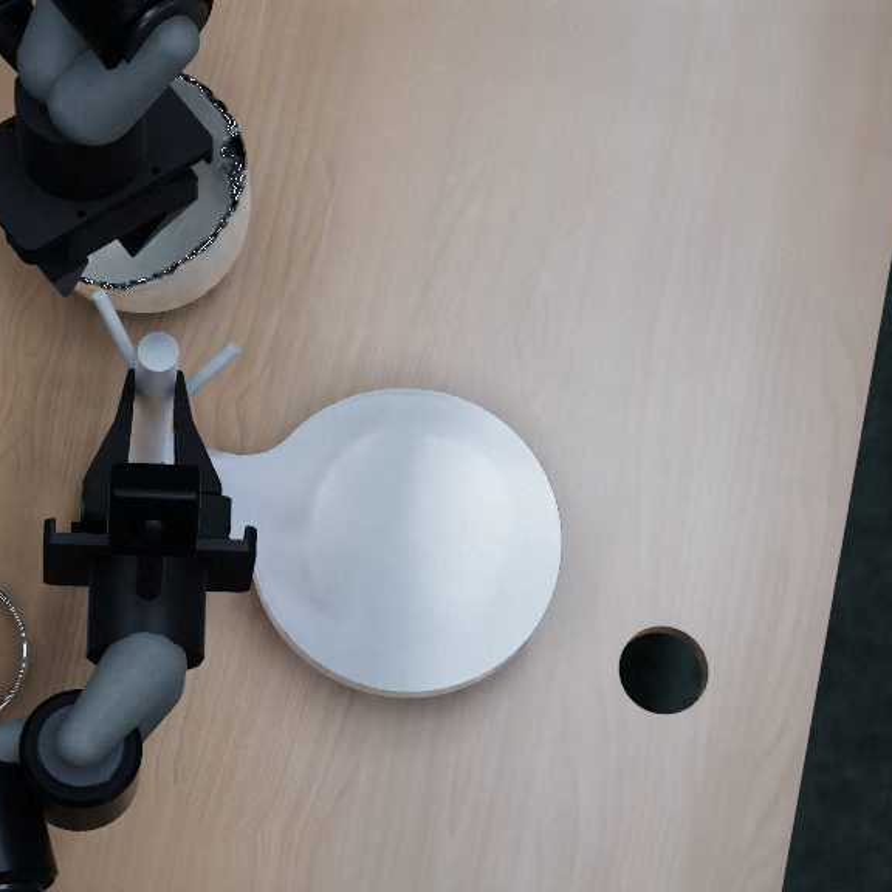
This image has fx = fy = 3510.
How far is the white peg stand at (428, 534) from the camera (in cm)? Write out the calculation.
Physical size ≈ 17.3 cm
Endpoints: (258, 595), (552, 490)
Apparent size = √((552 − 258)² + (595 − 490)²) = 312 px
Depth = focal length × physical size / apparent size = 3510 × 17.3 / 312 = 194.6 cm
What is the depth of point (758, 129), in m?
2.03
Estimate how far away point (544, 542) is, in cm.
192.2
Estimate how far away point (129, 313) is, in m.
1.98
